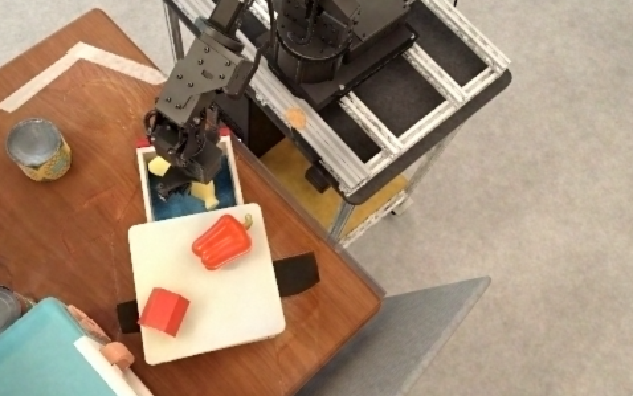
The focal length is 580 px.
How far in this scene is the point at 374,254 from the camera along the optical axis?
1.47m

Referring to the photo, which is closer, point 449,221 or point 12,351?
point 12,351

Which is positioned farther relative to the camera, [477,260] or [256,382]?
[477,260]

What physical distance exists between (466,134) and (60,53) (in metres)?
1.13

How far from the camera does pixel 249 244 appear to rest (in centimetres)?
60.5

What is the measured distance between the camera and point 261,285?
0.63 meters

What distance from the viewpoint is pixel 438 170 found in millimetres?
1577

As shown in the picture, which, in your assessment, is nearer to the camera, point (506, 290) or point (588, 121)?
point (506, 290)

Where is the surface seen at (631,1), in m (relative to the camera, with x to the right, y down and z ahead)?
(0.983, -0.611, 1.870)

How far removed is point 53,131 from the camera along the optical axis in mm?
716

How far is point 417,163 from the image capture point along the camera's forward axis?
1.58 m

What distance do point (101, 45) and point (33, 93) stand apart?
116mm

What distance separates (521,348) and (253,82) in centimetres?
100.0

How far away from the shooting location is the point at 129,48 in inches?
32.73

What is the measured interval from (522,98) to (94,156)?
1.30m

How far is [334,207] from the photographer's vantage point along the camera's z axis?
1322 mm

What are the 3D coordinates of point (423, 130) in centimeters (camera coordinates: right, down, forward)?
(15.4, -9.7, 84.9)
